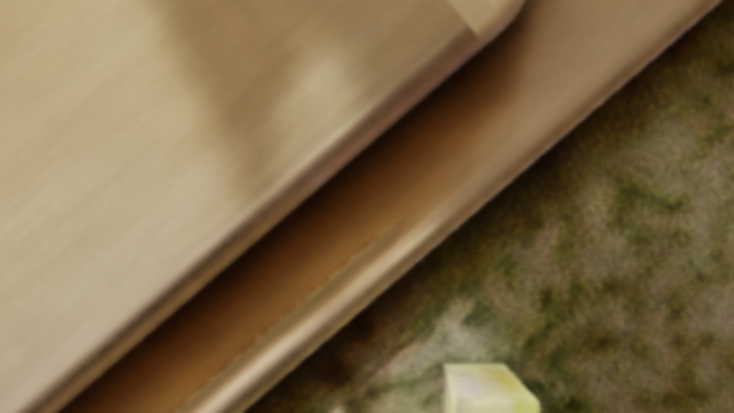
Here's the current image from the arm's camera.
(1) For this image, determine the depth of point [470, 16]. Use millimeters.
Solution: It's roughly 216 mm from the lens.
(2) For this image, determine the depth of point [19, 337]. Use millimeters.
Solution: It's roughly 231 mm from the lens.
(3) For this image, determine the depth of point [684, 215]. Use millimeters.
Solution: It's roughly 239 mm from the lens.
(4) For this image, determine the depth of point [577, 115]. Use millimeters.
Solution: It's roughly 231 mm from the lens.
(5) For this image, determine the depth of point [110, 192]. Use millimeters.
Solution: It's roughly 229 mm from the lens.
